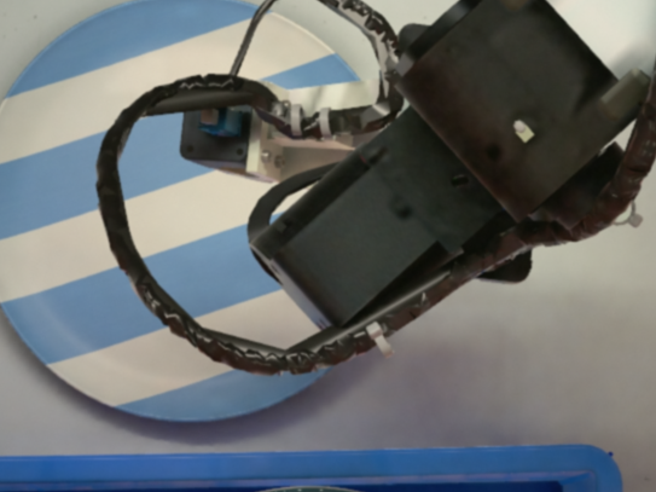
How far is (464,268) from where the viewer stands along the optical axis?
1.052 meters

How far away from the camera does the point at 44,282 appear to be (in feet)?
4.433

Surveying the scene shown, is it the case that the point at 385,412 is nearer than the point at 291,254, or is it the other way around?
the point at 291,254

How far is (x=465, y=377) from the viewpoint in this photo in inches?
53.70

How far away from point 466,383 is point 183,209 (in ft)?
0.520

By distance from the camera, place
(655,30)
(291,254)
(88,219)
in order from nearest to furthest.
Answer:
1. (655,30)
2. (291,254)
3. (88,219)

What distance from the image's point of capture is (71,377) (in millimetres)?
1341

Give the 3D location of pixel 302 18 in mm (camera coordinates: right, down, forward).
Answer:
(-12, -109, 1375)

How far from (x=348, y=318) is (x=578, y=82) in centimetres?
12.7

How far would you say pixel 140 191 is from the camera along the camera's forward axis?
1356 millimetres

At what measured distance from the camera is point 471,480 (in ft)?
4.375

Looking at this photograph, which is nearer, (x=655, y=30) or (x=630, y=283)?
(x=655, y=30)

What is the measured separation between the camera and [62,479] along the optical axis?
1256 mm

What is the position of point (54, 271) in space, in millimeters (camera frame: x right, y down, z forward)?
(-129, 12, 1352)

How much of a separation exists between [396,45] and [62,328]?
0.273 metres

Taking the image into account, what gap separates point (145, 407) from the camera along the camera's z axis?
1.342 m

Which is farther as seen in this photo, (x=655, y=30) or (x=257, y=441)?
(x=257, y=441)

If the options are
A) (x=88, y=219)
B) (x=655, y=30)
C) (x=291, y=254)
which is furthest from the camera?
(x=88, y=219)

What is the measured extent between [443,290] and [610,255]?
1.089ft

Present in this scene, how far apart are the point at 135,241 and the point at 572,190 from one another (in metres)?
0.396

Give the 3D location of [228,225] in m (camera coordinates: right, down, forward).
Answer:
(-0.047, -0.010, 1.356)

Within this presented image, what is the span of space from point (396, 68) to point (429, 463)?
0.267 metres

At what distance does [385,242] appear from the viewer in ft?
3.419
